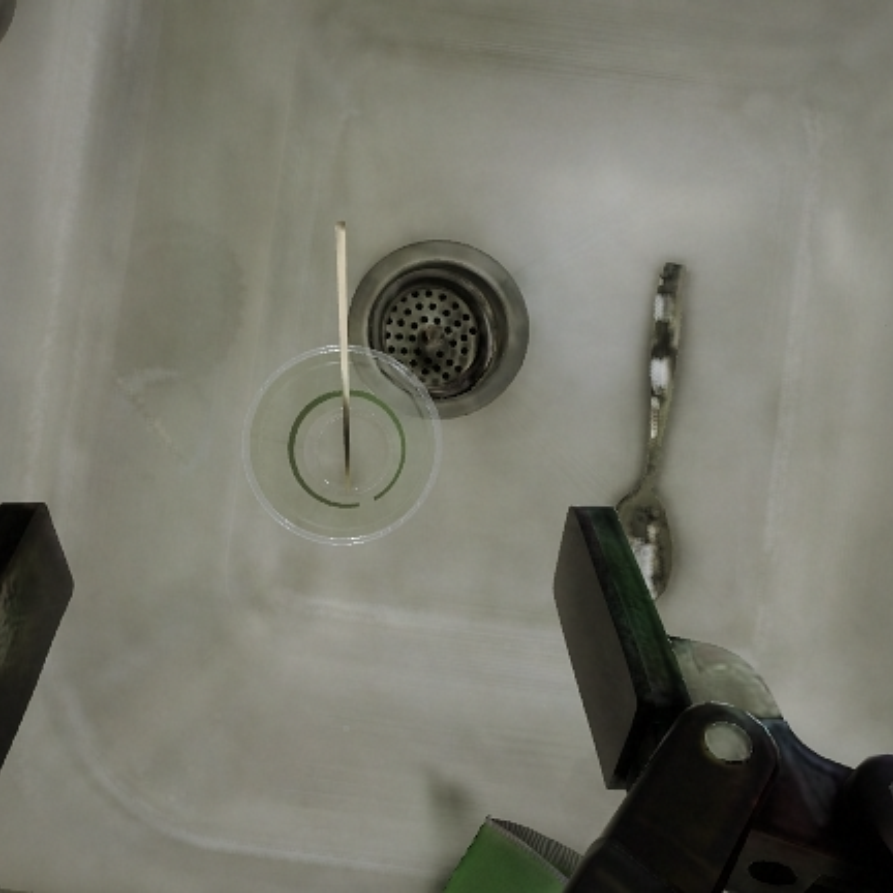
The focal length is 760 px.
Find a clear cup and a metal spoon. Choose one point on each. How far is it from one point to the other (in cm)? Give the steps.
Clear cup: pixel (377, 503), depth ≈ 41.4 cm
Metal spoon: pixel (656, 540), depth ≈ 46.0 cm
Gap in the image plane ≈ 17.2 cm
Depth gap = 46.0 - 41.4 = 4.6 cm
Straight-line distance = sqrt(gap in the image plane^2 + depth gap^2) = sqrt(17.2^2 + 4.6^2) = 17.8 cm
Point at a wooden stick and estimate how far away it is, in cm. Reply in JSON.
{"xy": [342, 317], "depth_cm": 33.3}
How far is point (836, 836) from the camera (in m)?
0.083
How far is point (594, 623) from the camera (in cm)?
11.0
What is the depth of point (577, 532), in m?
0.118
